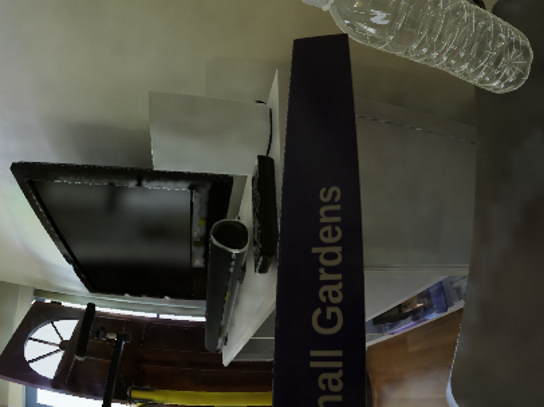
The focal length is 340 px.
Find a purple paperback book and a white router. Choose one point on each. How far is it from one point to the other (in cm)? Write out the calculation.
Purple paperback book: at (323, 272), depth: about 9.8 cm
White router: at (178, 135), depth: about 47.2 cm
Difference across the image: about 23.2 cm
Depth difference = 47.2 - 9.8 = 37.4 cm
Distance = sqrt(difference across the image^2 + depth difference^2) = sqrt(23.2^2 + 37.4^2) = 44.0 cm
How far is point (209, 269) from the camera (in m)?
0.707
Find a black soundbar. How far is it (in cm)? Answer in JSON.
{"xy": [225, 242], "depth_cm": 61.8}
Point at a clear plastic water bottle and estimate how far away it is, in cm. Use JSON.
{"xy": [367, 3], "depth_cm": 18.6}
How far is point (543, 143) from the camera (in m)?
0.221
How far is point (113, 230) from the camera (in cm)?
82.4
